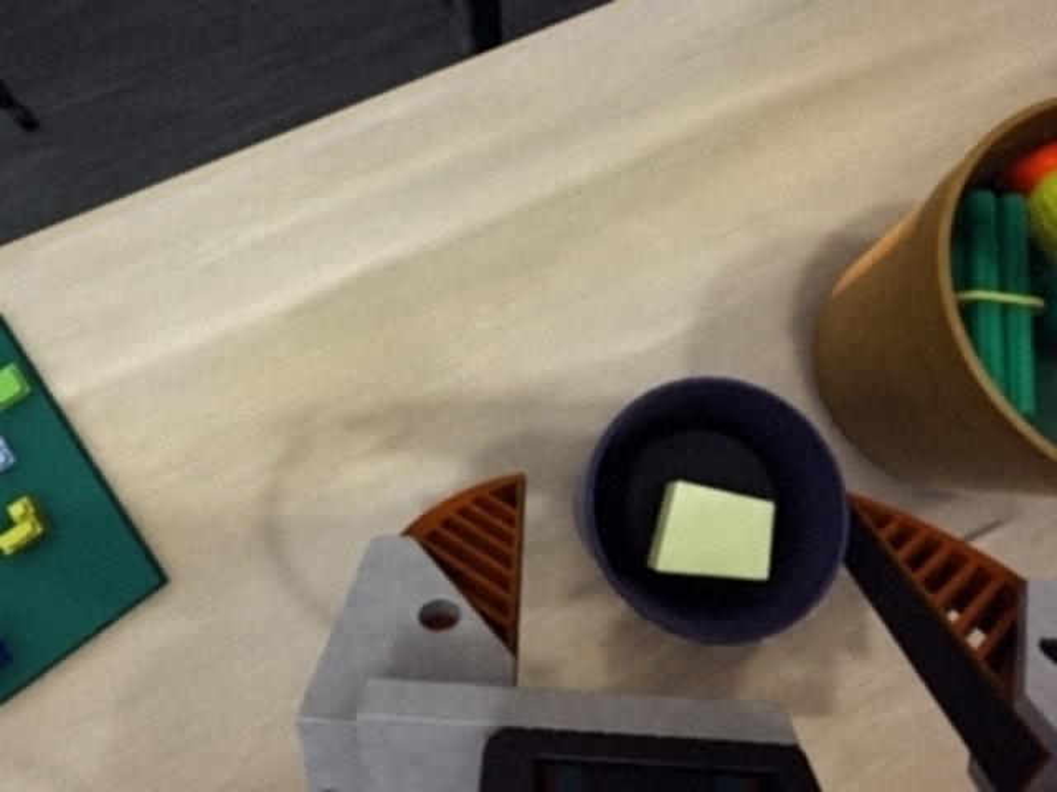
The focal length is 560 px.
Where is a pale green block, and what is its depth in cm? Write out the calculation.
Location: (701, 515)
Edges: (657, 525), (771, 536)
Apparent size = √((771 - 657)² + (536 - 525)²) = 115 px
Actual size ≈ 3.2 cm
Distance = focal length · actual size / apparent size = 560 · 3.2 / 115 = 15.6 cm
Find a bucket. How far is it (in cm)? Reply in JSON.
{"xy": [907, 327], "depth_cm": 18.6}
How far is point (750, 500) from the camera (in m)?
0.162
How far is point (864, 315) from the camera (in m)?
0.212
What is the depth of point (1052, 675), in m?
0.122
